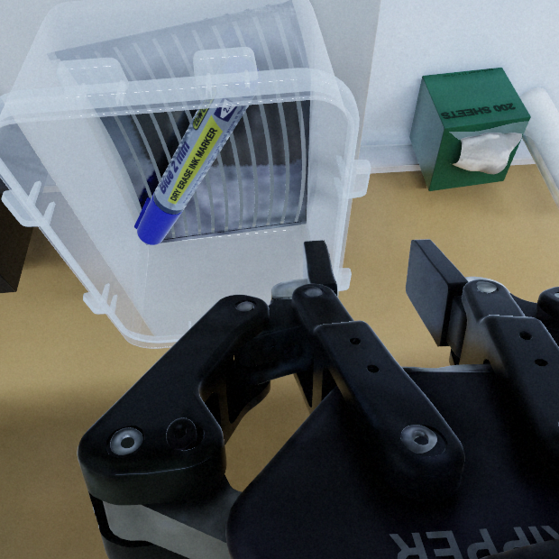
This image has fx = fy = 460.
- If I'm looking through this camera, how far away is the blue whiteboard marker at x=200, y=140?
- 214 mm.
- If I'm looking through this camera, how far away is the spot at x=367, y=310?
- 615 mm.
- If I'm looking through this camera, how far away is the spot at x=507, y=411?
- 85 mm.
